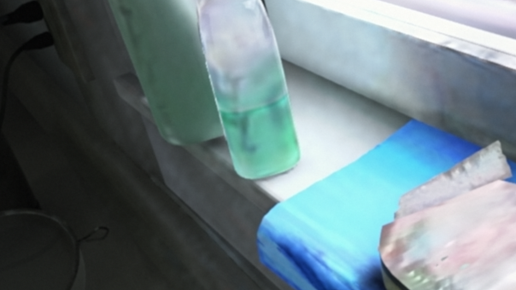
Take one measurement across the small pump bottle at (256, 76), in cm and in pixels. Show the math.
Physical size ≈ 4.1 cm
Opposite edges: (211, 88), (283, 70)
Apparent size = √((283 − 211)² + (88 − 70)²) = 74 px
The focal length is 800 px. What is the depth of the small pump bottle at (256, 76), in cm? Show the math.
Depth = focal length × physical size / apparent size = 800 × 4.1 / 74 = 44.3 cm
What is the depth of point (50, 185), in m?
1.10
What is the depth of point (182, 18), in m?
0.47
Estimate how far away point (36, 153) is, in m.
1.21
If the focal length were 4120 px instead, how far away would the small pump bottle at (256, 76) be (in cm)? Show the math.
Depth = focal length × physical size / apparent size = 4120 × 4.1 / 74 = 228.3 cm
